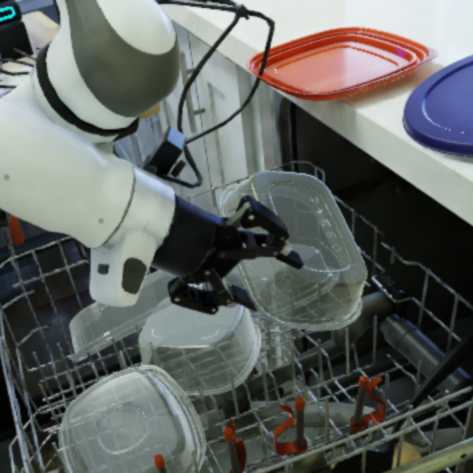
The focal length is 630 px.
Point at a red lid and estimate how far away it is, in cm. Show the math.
Position in the image: (352, 67)
Endpoints: (264, 81), (419, 42)
Size in pixels = √((419 − 264)² + (81 − 42)²) = 160 px
Real size ≈ 17.1 cm
Distance from the camera = focal length × real size ÷ size in pixels = 630 × 17.1 ÷ 160 = 67.3 cm
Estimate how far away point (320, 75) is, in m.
0.694
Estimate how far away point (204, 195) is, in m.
1.398
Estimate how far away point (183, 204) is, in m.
0.599
